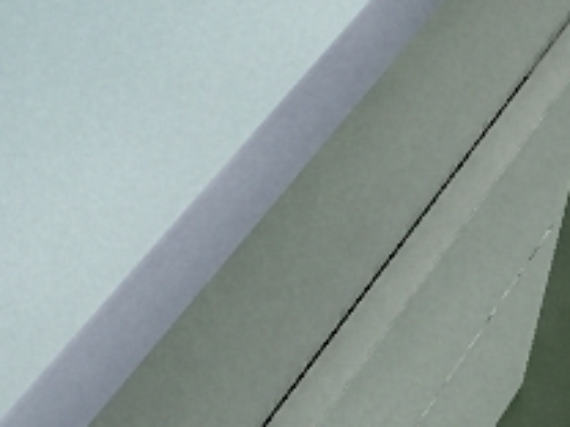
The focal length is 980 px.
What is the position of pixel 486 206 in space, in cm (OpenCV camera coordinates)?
(8.6, -0.4, 41.9)

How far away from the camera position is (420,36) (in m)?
0.315

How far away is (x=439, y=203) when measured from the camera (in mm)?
410

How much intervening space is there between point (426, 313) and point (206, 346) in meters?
0.151

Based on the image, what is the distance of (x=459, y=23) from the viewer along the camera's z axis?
0.337m

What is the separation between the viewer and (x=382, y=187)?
354 mm

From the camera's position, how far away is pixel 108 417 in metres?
0.268

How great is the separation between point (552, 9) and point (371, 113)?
0.492 ft

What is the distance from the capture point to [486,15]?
13.99 inches

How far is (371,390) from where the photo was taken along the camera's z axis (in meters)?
0.409

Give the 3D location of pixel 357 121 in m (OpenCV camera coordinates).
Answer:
(0.023, -0.028, 0.307)

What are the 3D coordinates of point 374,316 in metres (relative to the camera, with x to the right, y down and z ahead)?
(0.035, 0.040, 0.388)

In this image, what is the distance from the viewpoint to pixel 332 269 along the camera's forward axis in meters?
0.354

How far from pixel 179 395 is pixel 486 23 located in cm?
17.2

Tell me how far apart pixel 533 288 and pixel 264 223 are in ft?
1.292

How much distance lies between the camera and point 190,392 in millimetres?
304
